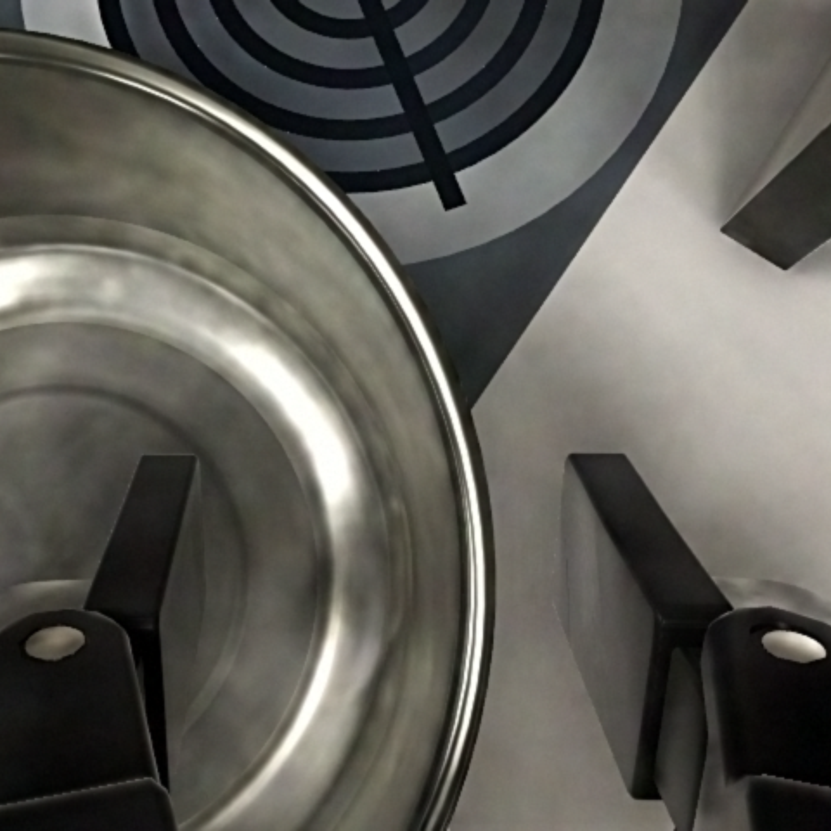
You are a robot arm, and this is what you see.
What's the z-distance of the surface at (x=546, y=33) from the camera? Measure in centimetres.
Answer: 16.8 centimetres
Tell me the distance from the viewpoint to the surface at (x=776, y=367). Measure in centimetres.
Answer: 15.6 centimetres
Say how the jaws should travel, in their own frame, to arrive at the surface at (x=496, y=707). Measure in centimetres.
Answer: 1.9 centimetres right, 3.6 centimetres down and 0.9 centimetres forward
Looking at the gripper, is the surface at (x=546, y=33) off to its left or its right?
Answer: Right
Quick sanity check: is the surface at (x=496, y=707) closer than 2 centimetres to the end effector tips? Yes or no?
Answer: No
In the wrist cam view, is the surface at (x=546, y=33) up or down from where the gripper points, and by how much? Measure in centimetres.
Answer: 6.0 centimetres up
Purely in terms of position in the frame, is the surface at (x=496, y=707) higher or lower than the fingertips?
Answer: Lower
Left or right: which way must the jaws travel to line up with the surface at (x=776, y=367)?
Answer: Right
